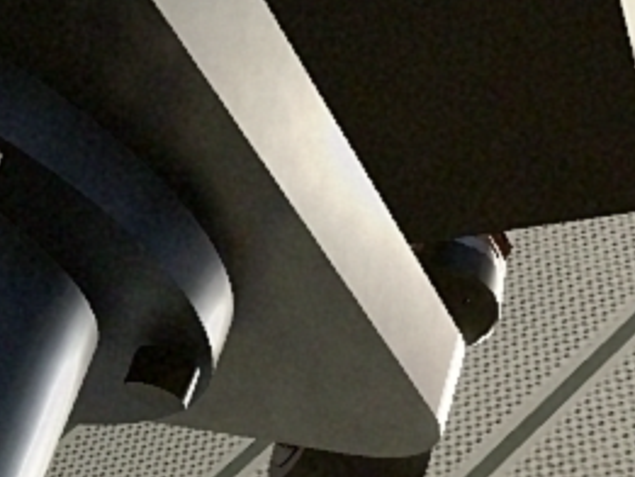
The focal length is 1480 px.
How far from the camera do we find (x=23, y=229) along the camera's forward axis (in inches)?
7.59

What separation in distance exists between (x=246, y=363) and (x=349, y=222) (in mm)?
47

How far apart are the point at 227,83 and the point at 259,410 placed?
3.93 inches

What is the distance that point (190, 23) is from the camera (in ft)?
0.524

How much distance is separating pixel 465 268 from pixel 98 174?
12.12 inches

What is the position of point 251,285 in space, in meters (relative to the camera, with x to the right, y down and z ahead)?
(-0.009, 0.007, 0.210)

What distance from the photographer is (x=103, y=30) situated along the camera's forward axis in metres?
0.161

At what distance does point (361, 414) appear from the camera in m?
0.243

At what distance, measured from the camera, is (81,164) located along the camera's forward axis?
0.178 meters

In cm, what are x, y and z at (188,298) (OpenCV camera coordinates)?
(-1.7, 0.8, 19.7)

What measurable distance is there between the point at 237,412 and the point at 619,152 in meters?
0.099

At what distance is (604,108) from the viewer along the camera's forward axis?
0.971ft

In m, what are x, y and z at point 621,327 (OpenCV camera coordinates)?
(0.270, 0.079, 1.324)

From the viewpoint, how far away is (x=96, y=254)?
0.193 metres

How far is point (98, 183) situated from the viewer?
179mm

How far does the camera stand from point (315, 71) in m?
0.301
